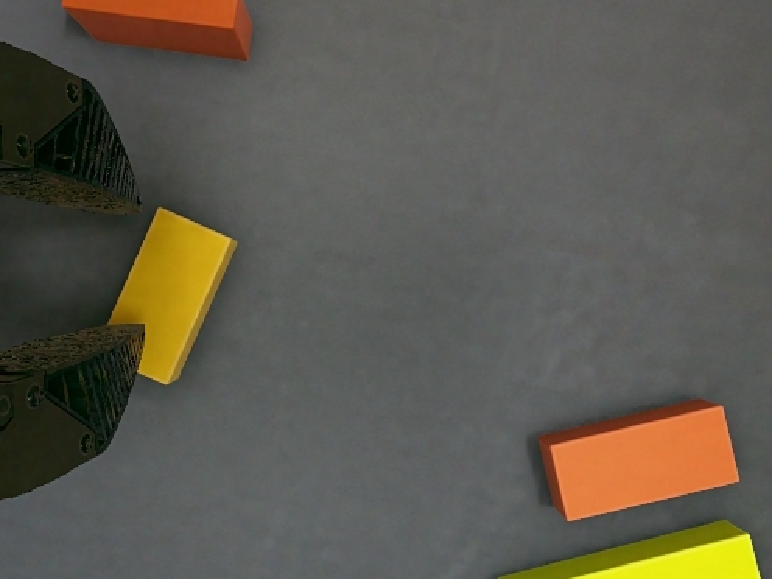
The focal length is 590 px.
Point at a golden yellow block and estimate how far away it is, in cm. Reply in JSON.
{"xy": [193, 262], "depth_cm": 21.0}
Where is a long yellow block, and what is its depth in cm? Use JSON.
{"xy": [708, 565], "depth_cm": 21.2}
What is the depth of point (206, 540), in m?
0.227
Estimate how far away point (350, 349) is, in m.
0.225
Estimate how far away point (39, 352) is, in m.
0.147
